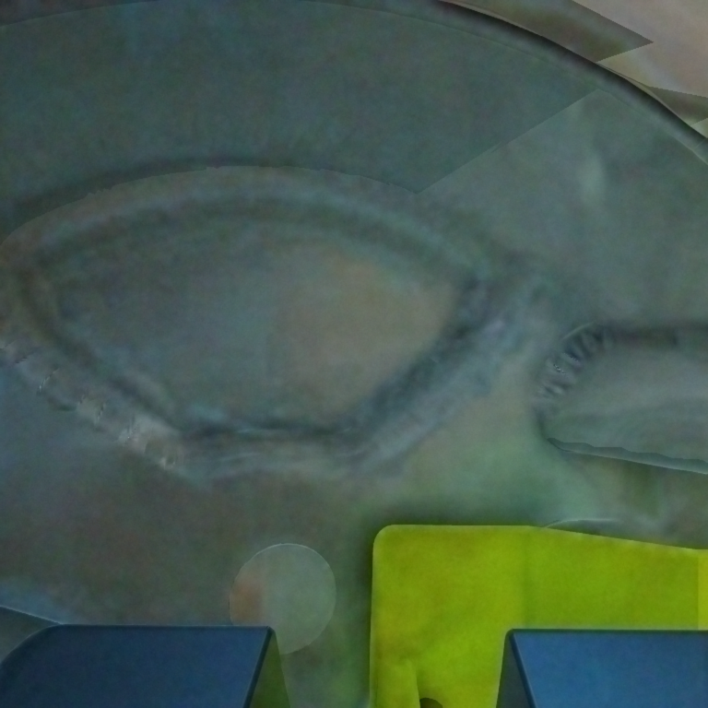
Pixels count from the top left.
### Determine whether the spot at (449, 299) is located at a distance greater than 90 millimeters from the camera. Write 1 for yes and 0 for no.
1

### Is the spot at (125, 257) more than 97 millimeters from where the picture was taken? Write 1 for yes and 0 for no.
1

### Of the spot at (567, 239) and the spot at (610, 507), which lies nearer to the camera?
the spot at (567, 239)

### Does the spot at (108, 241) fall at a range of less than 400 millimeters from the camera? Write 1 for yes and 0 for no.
1

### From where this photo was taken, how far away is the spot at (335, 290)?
approximately 171 millimeters

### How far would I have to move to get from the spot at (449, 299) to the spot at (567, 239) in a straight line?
approximately 42 millimeters

